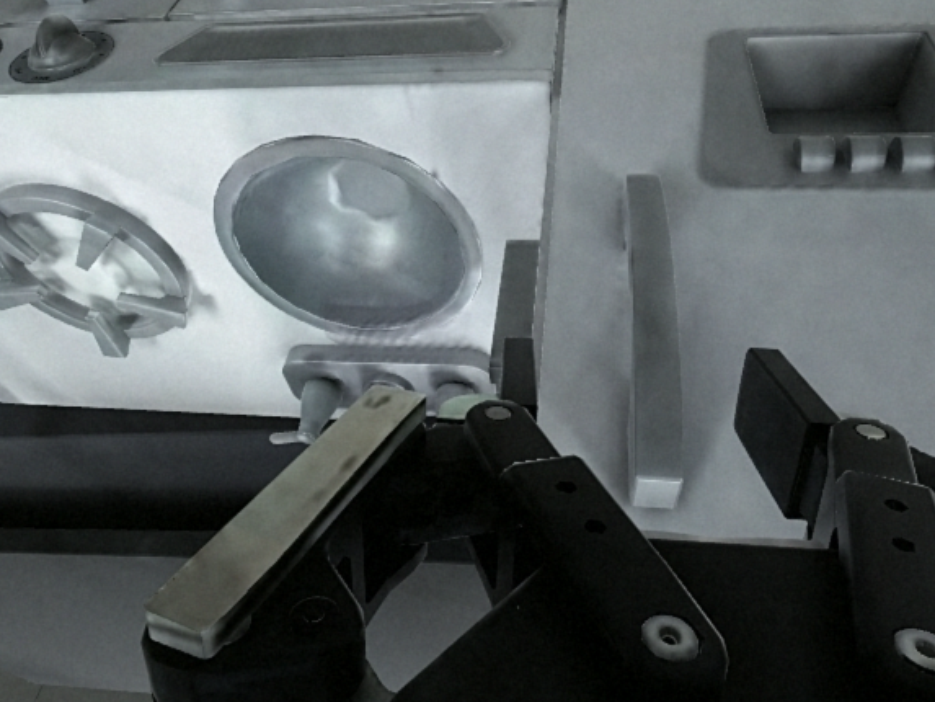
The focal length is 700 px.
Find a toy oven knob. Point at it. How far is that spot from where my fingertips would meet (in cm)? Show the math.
Where the fingertips would meet: pixel (635, 375), depth ≈ 17.2 cm
Toy oven knob: pixel (51, 48), depth ≈ 39.8 cm
Ahead = object depth − fingertip depth = 39.8 − 17.2 = 22.6 cm
Right of the fingertips ≈ -27.9 cm
Down from the fingertips ≈ -17.3 cm
Distance = √(ahead² + right² + down²) = √(22.6² + (-27.9)² + (-17.3)²) = 39.9 cm
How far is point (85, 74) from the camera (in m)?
0.395
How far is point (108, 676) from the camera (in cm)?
102.5
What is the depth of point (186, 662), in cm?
7.3
